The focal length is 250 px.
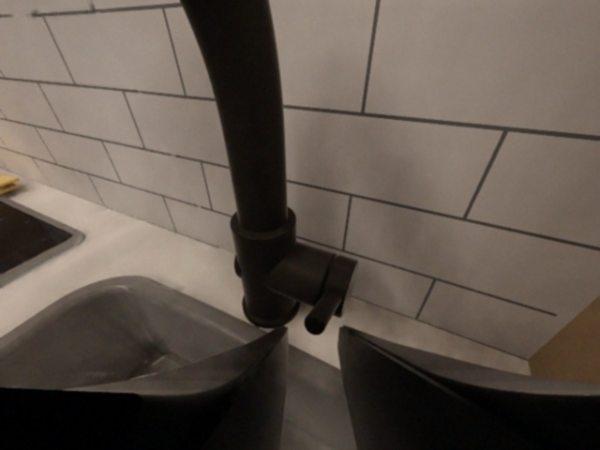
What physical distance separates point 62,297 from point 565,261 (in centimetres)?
26.2

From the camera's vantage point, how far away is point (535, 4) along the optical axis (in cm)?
6.7

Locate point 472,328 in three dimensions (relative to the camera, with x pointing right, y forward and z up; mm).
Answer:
(94, 135, -56)

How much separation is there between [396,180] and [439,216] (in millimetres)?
25

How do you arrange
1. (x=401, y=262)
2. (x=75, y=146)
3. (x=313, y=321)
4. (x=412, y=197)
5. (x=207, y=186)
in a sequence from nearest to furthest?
(x=313, y=321) < (x=412, y=197) < (x=401, y=262) < (x=207, y=186) < (x=75, y=146)

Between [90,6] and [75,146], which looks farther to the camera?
[75,146]

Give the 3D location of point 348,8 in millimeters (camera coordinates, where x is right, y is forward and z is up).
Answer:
(17, 85, 74)

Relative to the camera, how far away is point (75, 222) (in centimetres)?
23.0

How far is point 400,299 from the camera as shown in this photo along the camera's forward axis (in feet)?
0.479

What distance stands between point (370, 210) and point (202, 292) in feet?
0.395

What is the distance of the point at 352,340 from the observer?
0.070 m

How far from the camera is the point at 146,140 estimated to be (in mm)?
169

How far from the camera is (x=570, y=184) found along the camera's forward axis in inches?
3.33

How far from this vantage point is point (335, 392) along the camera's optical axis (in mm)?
114

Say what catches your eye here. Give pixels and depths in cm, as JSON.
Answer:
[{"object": "tap lever", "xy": [344, 282], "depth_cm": 10.8}]

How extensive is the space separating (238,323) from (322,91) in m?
0.126

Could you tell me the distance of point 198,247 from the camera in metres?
0.203

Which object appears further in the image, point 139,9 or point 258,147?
point 139,9
